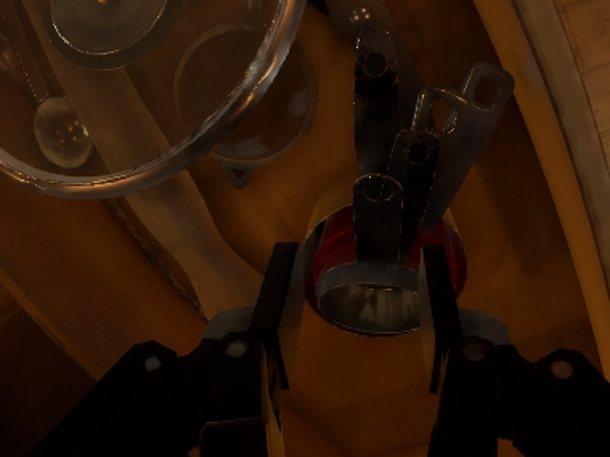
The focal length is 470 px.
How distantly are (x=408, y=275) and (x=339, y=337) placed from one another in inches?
4.96

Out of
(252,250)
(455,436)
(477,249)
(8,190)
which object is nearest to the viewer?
(455,436)

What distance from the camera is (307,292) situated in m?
0.242

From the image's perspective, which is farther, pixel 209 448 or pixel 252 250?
pixel 252 250

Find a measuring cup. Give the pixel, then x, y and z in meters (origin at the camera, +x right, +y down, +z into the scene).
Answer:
[361,302], at (0.031, 0.040, 0.252)

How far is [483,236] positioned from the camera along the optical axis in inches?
10.08

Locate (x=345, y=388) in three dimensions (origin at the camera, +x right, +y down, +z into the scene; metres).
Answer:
(0.029, 0.124, 0.348)

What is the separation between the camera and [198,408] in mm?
97

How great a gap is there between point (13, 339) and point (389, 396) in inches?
40.12

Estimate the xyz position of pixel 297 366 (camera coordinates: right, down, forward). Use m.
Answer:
(-0.007, 0.102, 0.339)

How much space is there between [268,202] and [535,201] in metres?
0.150

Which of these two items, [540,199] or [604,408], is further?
[540,199]

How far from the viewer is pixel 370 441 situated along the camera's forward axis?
0.390 m

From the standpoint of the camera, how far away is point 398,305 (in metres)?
0.247

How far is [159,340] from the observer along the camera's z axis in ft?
0.920

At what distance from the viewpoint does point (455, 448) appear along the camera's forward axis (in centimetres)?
6.9

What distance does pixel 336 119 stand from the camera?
230 millimetres

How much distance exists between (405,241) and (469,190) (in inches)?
2.85
